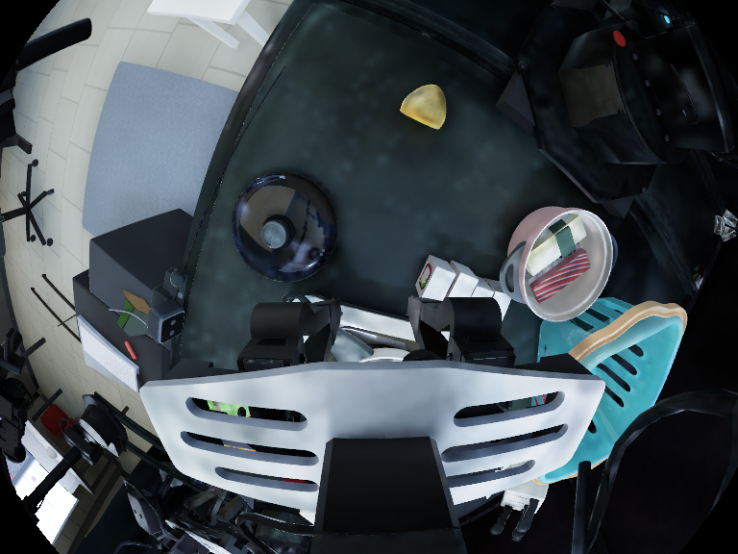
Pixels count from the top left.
Are the camera and the red-white striped block at pixel (543,291) more than 20 centimeters apart?
1: Yes
2: No
Answer: 1
distance from the point at (309,54) to the dark round lid at pixel (284,220)?
1: 6.9 centimeters
2: 10.8 centimeters
3: 16.9 centimeters
Answer: 3
Does the dark round lid at pixel (284,220) lie beyond 54 centimeters of the camera?
1: Yes
2: No
Answer: 2
Which is nearer to us in this shot, the point at (301,22) or the point at (201,236)?
1: the point at (301,22)
2: the point at (201,236)
Answer: 1
Camera-to-point at (476,456) range?
1: 7.0 centimeters
2: 1.5 centimeters
3: 0.7 centimeters
4: 3.2 centimeters
Answer: 1
Depth check: is the point at (303,496) in front of the point at (309,54) from the camera's point of view?
1: Yes
2: No
Answer: 1
Report the depth value at the point at (338,186).
1: 12.4 centimeters
2: 2.7 centimeters
3: 5.8 centimeters
4: 26.4 centimeters
Answer: 4
